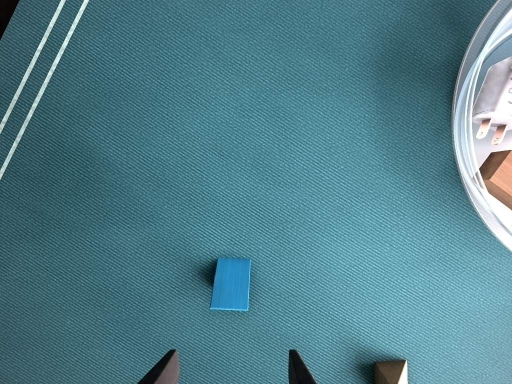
depth at the blue triangle block @ 236,276 (cm):
17.1
width across the blue triangle block @ 236,276 (cm):
2.7
